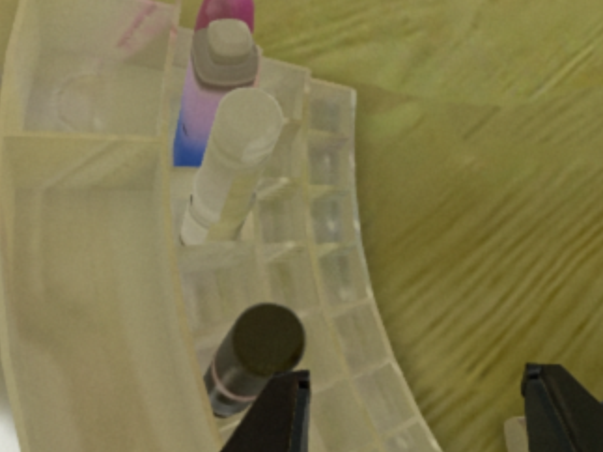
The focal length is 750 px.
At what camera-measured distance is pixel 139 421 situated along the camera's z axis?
0.25 metres

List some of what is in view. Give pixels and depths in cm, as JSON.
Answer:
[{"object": "silver lipstick", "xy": [224, 193], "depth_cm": 22.0}]

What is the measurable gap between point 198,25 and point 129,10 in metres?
0.03

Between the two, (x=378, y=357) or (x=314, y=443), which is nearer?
(x=314, y=443)

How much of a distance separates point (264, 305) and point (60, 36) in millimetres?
150

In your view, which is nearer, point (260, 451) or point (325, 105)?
point (260, 451)

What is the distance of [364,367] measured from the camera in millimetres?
259

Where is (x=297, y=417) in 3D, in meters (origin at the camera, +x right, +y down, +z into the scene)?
(0.000, 0.023, 0.091)

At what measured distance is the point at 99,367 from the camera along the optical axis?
0.824 ft

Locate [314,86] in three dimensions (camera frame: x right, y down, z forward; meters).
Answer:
(0.005, -0.055, 0.298)

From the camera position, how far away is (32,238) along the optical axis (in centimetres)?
26.1

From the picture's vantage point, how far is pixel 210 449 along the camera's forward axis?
22.3 centimetres

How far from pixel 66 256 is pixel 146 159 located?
4.3cm

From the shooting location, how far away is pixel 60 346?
0.25 meters

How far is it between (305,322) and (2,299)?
9.9cm

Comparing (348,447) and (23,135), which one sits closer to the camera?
(23,135)

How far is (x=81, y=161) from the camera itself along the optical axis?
0.25 metres

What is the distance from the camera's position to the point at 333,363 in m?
0.26
